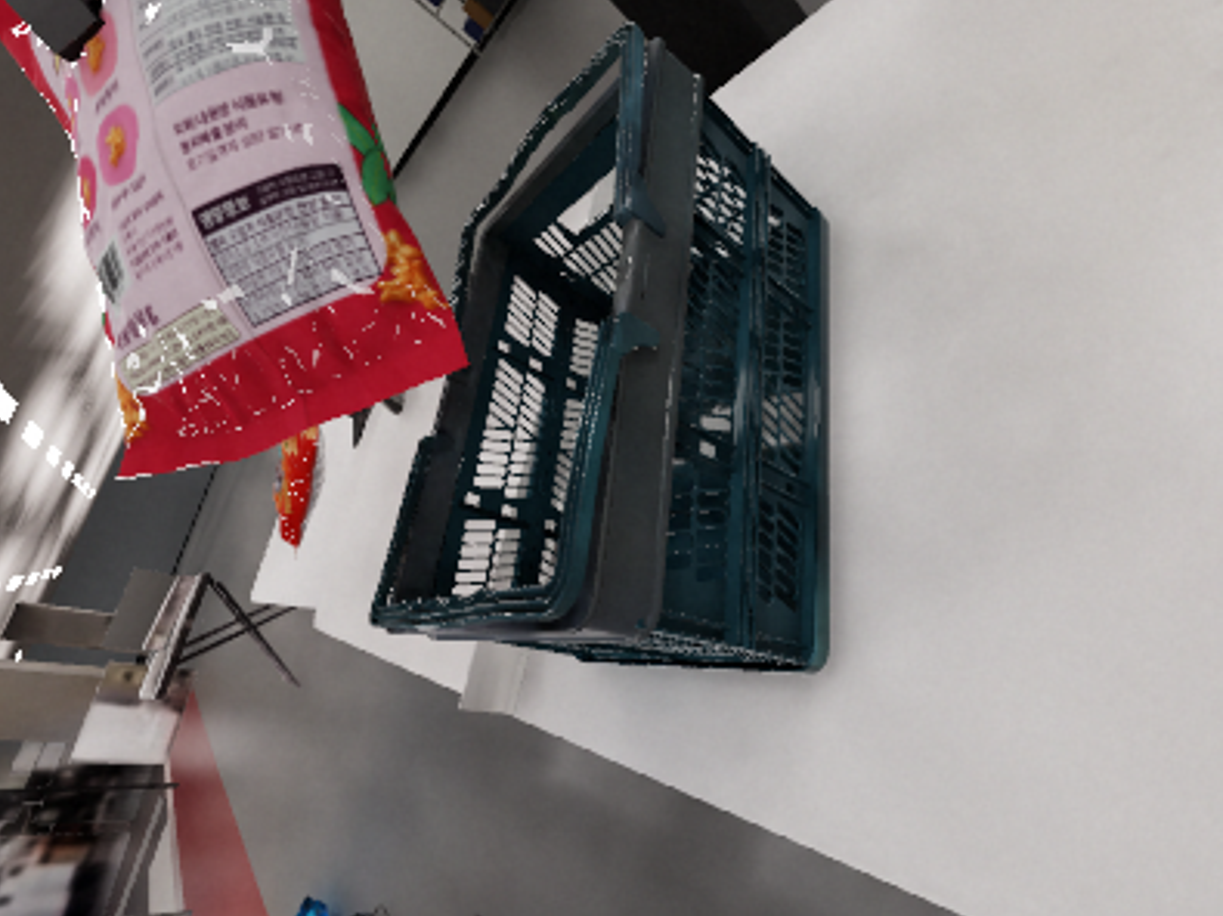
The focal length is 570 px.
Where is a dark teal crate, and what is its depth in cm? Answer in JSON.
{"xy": [679, 434], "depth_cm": 25.4}
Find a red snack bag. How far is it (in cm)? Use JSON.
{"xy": [252, 320], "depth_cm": 20.6}
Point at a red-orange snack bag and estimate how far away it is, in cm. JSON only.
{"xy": [292, 490], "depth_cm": 71.8}
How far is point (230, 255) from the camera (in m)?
0.20
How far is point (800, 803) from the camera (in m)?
0.28
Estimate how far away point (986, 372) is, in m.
0.28
